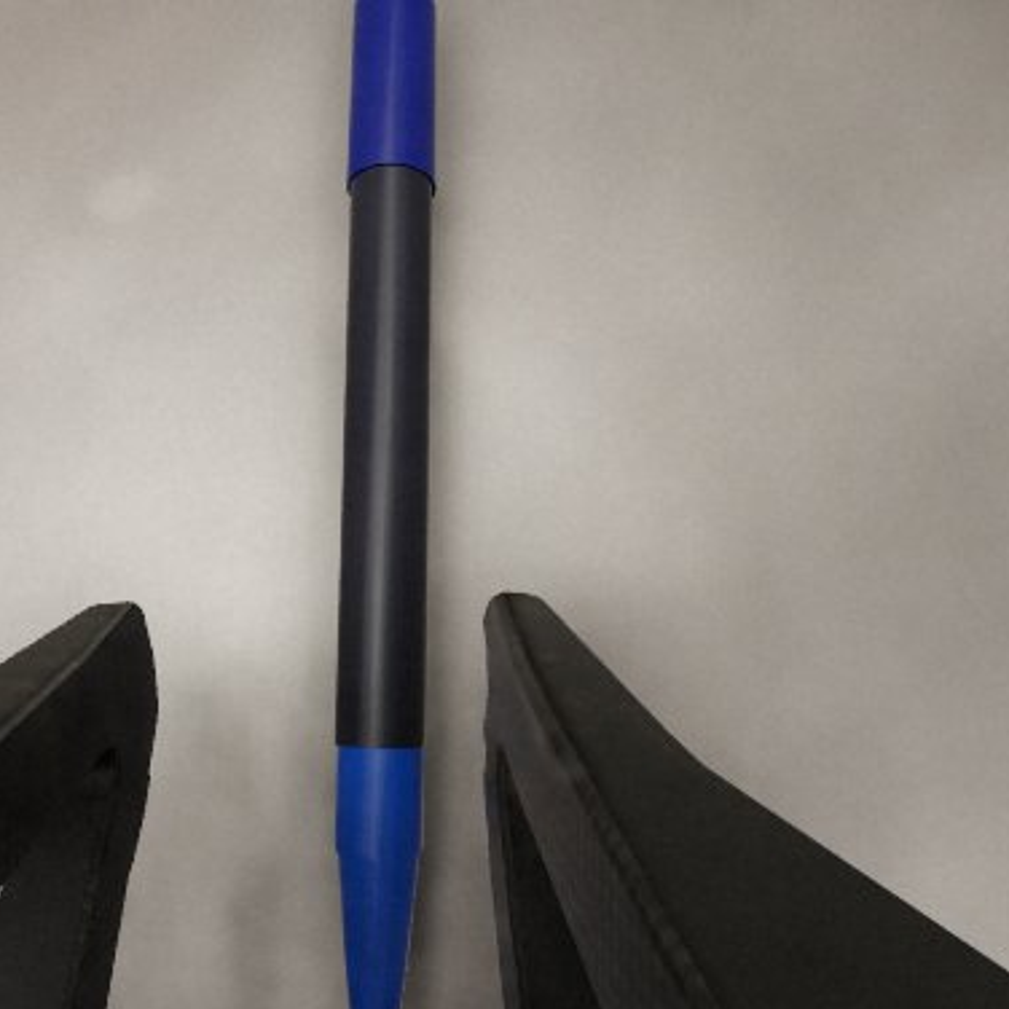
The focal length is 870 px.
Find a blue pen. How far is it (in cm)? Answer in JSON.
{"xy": [398, 95], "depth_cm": 10.8}
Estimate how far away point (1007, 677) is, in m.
0.105
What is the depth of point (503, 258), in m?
0.117
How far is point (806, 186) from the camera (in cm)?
11.7
